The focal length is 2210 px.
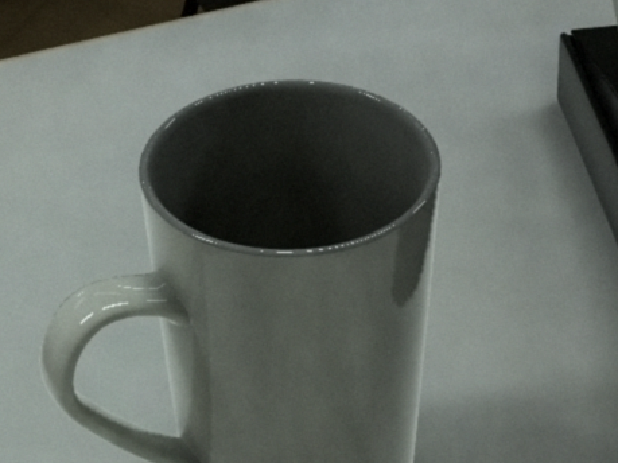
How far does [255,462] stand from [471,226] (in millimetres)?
190

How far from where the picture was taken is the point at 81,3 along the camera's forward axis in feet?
7.47

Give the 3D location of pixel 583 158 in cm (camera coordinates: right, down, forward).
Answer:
(10.2, -2.7, 82.8)

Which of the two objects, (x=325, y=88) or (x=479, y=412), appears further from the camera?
(x=479, y=412)

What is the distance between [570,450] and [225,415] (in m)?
0.13

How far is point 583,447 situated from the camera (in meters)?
0.71

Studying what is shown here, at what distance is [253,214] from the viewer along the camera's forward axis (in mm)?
673

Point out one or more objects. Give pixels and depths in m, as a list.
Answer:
- white mug (263, 372): 0.615 m

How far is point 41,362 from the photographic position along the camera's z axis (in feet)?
2.02

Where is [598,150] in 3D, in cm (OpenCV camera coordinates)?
(10.4, -2.9, 80.2)

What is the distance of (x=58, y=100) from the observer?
870 mm

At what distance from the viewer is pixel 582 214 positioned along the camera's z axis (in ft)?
2.64

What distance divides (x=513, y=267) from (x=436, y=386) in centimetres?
6.9

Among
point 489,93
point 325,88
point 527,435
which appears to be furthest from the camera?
point 489,93

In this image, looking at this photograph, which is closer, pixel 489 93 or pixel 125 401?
pixel 125 401

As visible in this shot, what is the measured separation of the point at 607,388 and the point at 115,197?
0.660 ft

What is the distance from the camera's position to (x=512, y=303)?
76.7cm

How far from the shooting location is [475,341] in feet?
2.46
